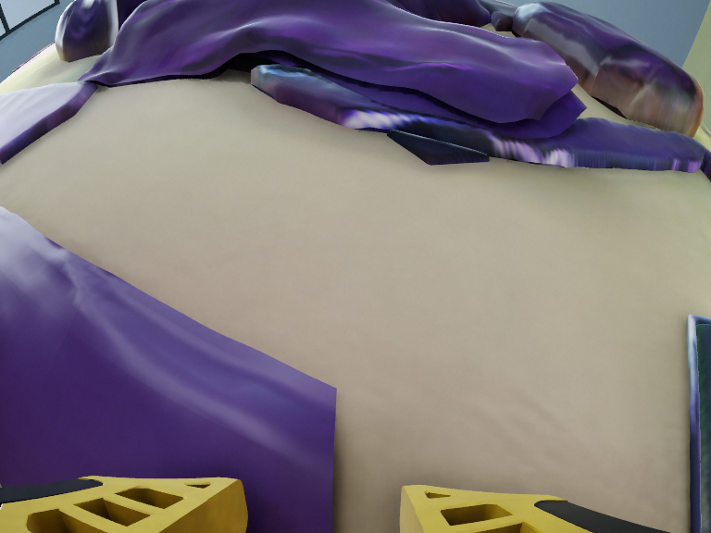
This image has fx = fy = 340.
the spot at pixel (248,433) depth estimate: 8.2cm
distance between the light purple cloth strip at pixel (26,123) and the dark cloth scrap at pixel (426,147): 34.8cm
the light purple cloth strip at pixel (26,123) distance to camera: 18.8cm
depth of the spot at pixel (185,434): 8.0cm
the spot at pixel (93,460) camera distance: 7.4cm
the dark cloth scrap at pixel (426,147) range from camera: 15.4cm
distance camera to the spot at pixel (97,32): 27.8cm
